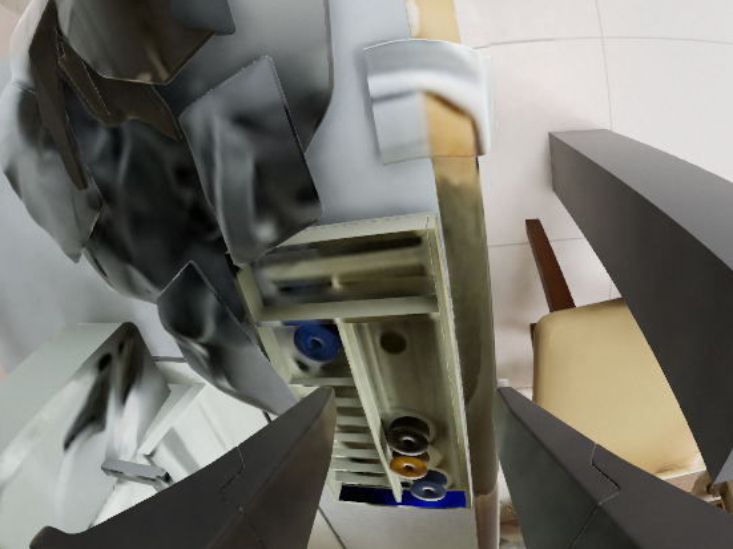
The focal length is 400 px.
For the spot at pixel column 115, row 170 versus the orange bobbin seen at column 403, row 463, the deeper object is the orange bobbin seen at column 403, row 463.
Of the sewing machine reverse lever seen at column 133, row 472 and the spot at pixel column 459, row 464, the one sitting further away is the spot at pixel column 459, row 464.
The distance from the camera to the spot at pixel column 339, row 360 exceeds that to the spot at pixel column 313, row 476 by 10.4 centimeters.
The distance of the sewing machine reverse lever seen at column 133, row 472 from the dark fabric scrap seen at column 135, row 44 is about 16.9 centimeters.
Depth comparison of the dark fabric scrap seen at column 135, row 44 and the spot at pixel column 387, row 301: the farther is the spot at pixel column 387, row 301.
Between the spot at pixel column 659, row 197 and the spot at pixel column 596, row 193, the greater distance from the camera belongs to the spot at pixel column 596, row 193.
